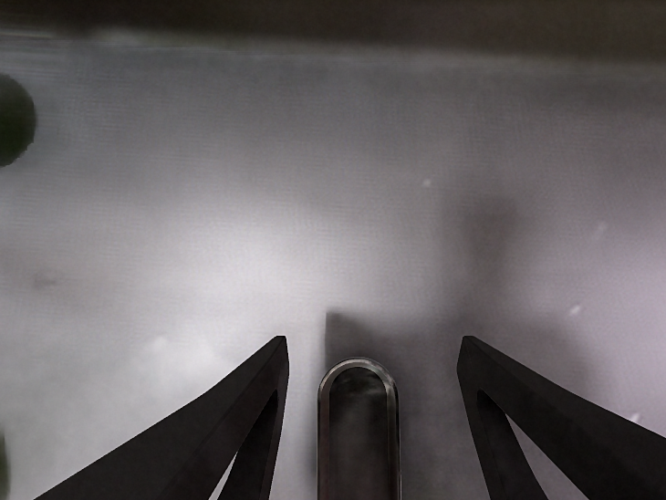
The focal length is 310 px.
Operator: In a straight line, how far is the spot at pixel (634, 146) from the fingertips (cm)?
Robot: approx 14.9 centimetres
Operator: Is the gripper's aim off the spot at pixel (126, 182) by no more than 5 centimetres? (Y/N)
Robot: N.
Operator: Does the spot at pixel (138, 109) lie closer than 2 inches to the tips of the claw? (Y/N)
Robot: N.
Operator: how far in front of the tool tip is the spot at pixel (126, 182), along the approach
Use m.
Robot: Roughly 0.065 metres ahead of the tips.
